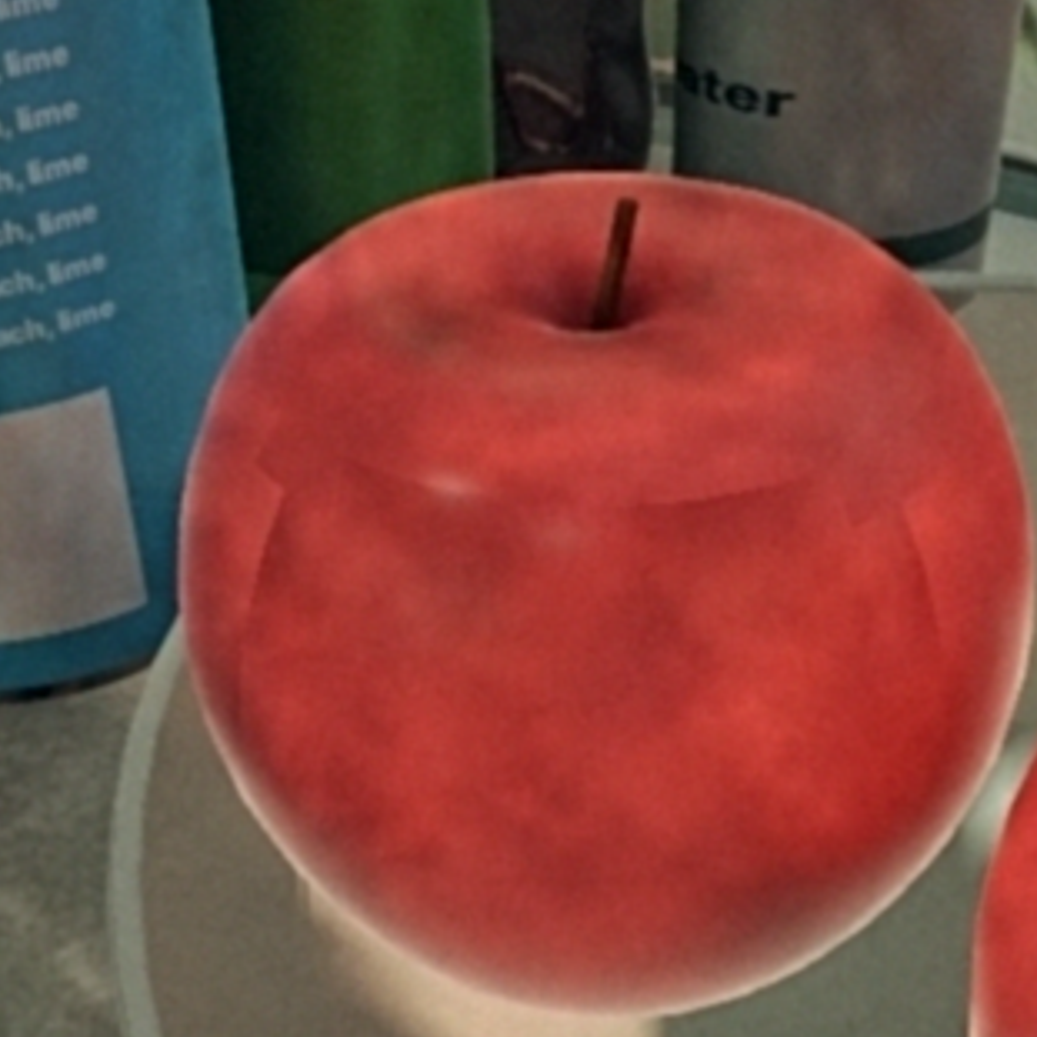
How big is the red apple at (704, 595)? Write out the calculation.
True size ≈ 6.7 cm
Edge pixels: (180, 595), (1033, 595)
Apparent size = 1033 - 180 = 853 px
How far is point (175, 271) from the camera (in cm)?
17.5
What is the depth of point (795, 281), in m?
0.115
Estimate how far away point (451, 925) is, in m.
0.110
